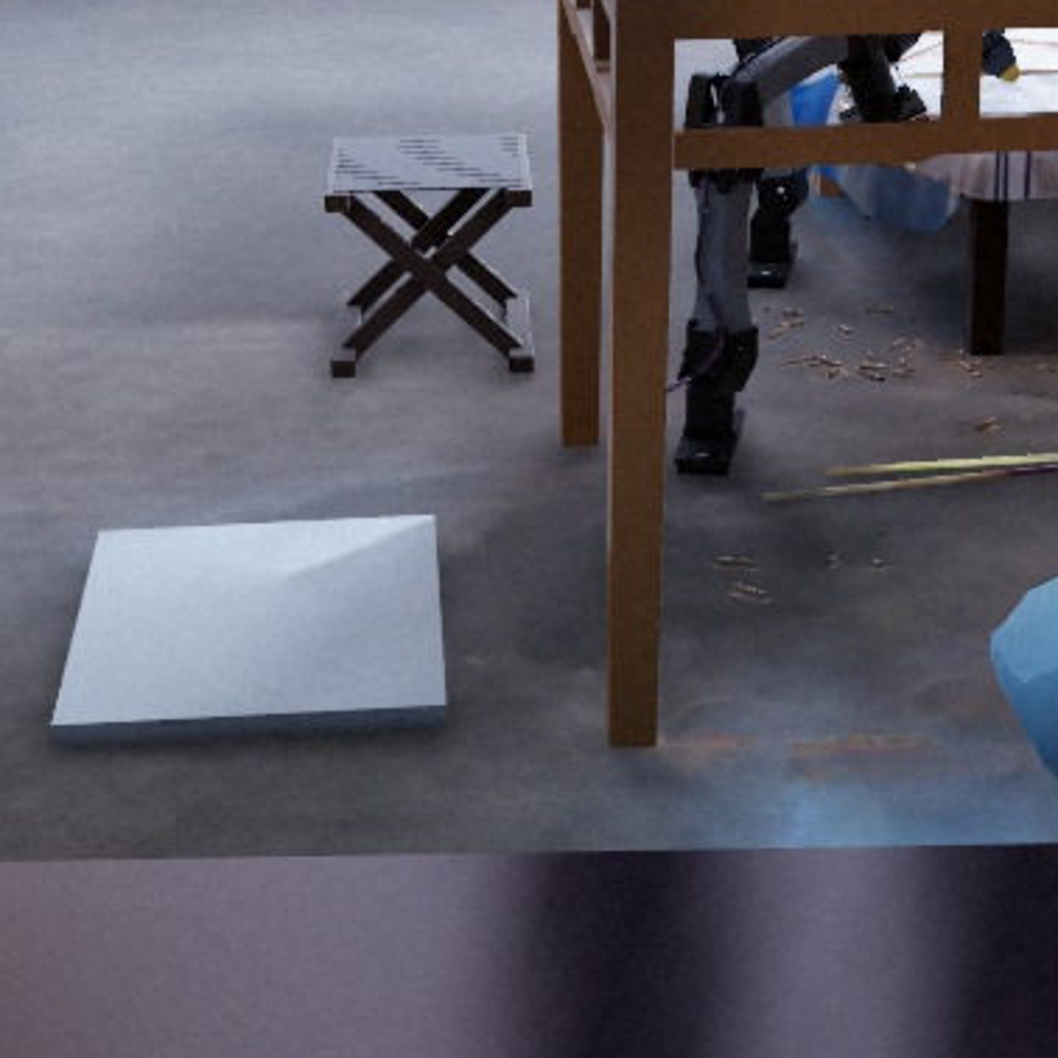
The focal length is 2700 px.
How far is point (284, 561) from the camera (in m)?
3.113
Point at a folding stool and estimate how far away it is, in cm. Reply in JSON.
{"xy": [351, 169], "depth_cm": 382.6}
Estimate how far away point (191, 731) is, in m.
2.739
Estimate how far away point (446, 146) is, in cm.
392.9
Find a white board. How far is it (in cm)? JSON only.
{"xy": [284, 639], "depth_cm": 290.7}
